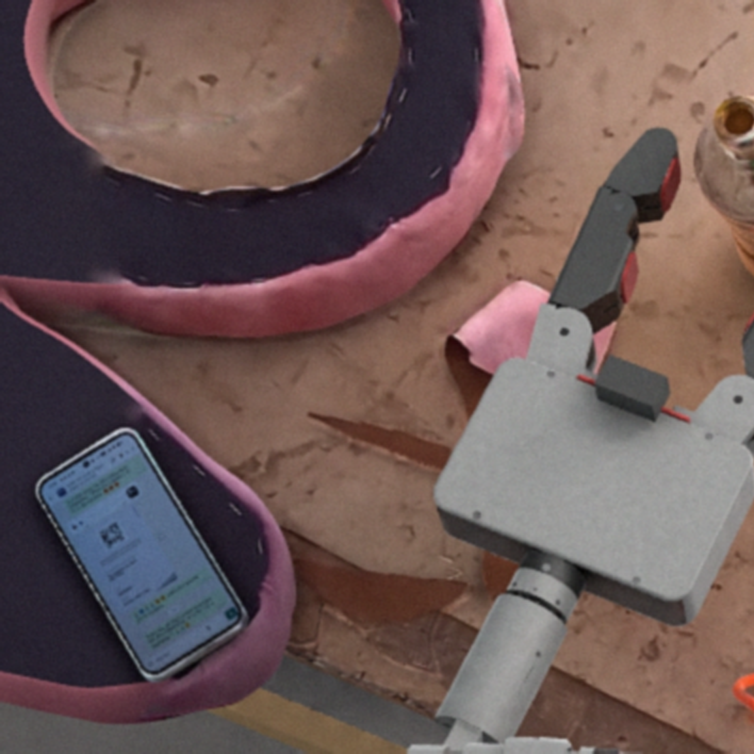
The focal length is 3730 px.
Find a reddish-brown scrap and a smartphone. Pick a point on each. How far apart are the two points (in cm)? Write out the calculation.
Reddish-brown scrap: pixel (370, 602), depth ≈ 252.2 cm
Smartphone: pixel (151, 611), depth ≈ 243.5 cm
Gap across the image ≈ 13.7 cm
Depth gap = 252.2 - 243.5 = 8.7 cm
Total distance = √(gap across the image² + depth gap²) = √(13.7² + 8.7²) = 16.2 cm
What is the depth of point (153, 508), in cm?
246.1
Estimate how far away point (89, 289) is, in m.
2.539
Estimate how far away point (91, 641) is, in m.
2.441
